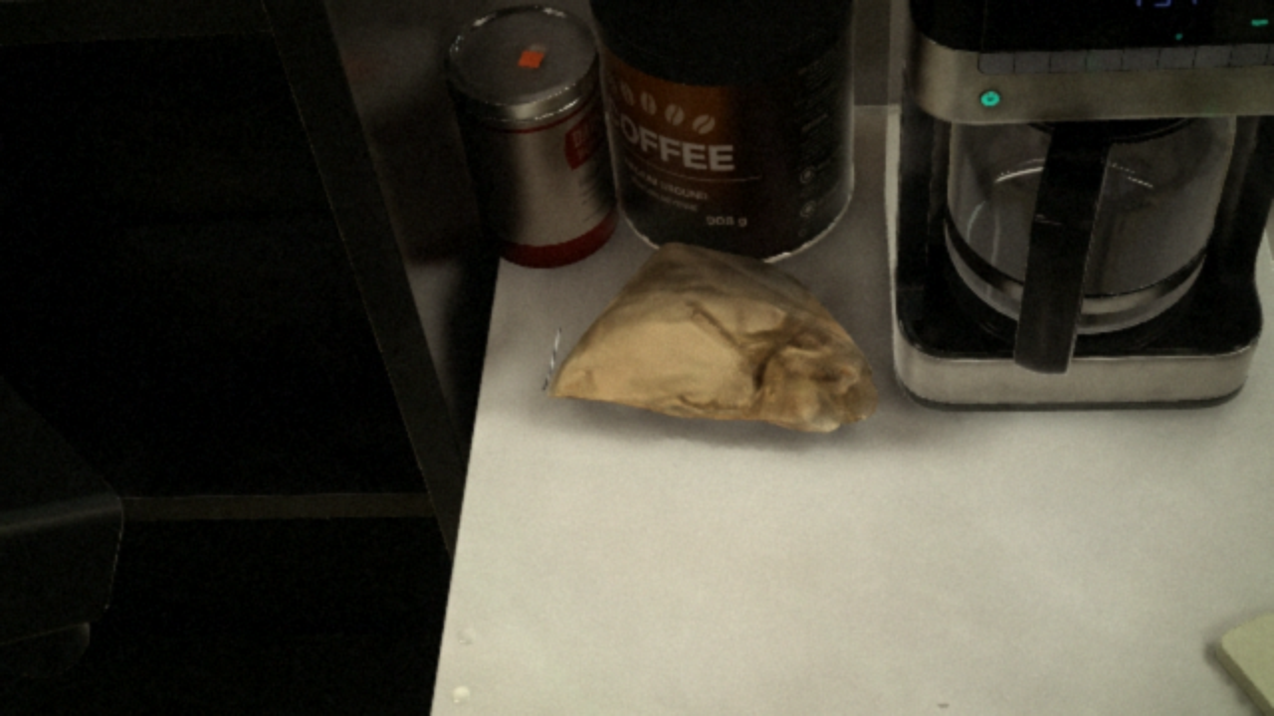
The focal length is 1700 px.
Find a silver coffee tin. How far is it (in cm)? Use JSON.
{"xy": [530, 219], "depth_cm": 105.3}
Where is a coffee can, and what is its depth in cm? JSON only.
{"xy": [729, 185], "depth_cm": 101.8}
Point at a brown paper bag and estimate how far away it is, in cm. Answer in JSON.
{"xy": [691, 351], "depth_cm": 96.1}
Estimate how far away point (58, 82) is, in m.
1.232
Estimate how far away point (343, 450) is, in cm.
116.7
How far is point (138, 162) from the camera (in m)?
1.292
